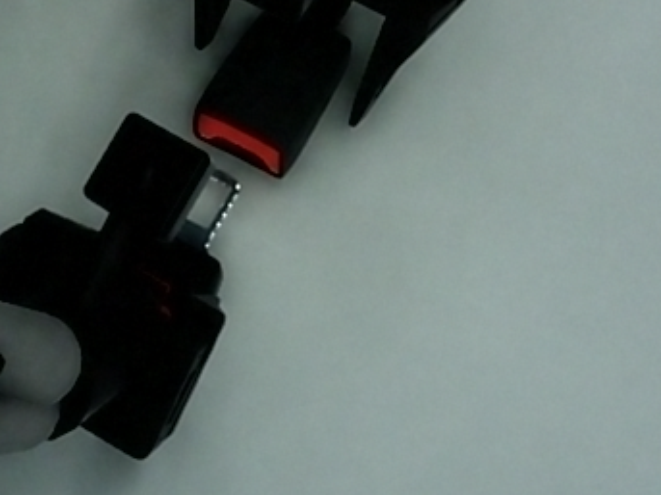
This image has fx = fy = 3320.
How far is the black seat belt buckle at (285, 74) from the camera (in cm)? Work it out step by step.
True size ≈ 5.1 cm
Edges: (235, 47), (330, 100)
Size in the image = √((330 - 235)² + (100 - 47)²) = 109 px
Depth = focal length × true size / size in the image = 3320 × 5.1 / 109 = 155.3 cm
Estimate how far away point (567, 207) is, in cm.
156.0
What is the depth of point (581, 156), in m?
1.571
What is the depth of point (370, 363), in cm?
153.0
